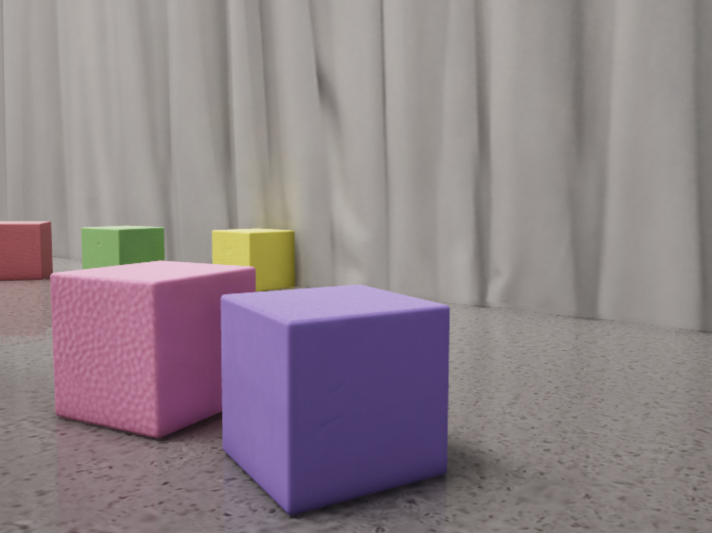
Checking: how far is the red block near x=33, y=248 from my camera right now? I need it in centimeters. Leave out the unit.
Answer:
66.8
How far does the camera sit from the pink block near x=131, y=316? I need it in centimeters. Leave out the unit.
Answer:
23.6
Can you tell me whether the point at x=281, y=70 or the point at x=200, y=477 is closer to the camera?
Answer:
point at x=200, y=477
